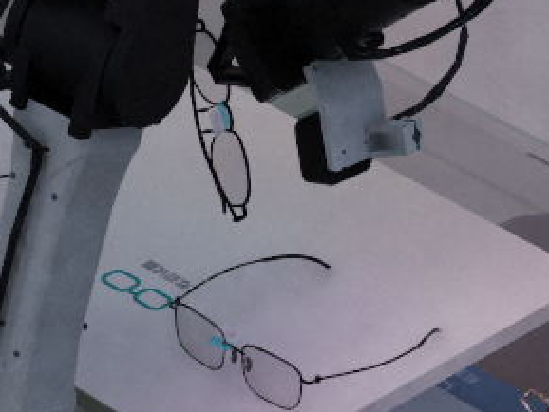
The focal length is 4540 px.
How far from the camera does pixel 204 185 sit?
10.317 feet

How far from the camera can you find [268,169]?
3161 mm

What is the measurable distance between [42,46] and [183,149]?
0.62 meters

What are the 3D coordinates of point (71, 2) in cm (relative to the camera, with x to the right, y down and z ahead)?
(-11.5, -11.5, 257.4)

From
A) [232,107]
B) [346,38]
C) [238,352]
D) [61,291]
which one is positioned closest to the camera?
[61,291]

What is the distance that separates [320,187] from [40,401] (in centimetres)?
55.8

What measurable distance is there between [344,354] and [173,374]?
0.373 feet

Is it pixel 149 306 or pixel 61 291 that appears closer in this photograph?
pixel 61 291

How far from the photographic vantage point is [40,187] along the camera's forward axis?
2587mm

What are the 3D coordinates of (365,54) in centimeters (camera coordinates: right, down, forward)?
(5.6, -9.3, 276.8)

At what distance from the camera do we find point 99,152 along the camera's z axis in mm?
2576

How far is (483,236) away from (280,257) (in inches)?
5.87

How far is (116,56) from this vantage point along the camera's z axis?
100.00 inches

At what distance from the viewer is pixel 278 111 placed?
127.11 inches

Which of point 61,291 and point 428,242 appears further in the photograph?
point 428,242

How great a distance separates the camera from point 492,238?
3086 millimetres

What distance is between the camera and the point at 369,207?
311.9cm
